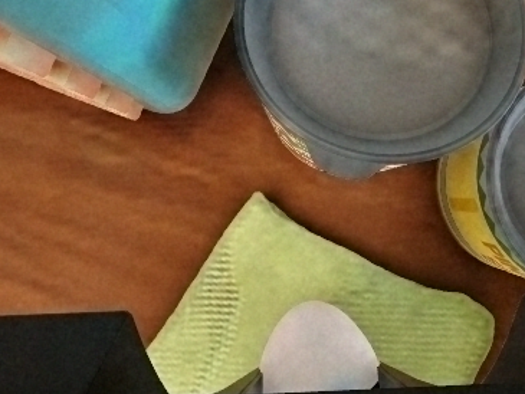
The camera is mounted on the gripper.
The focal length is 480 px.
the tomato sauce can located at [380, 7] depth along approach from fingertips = 1.4 centimeters.
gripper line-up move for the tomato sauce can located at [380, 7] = 1.7 centimeters to the right, 11.1 centimeters up.
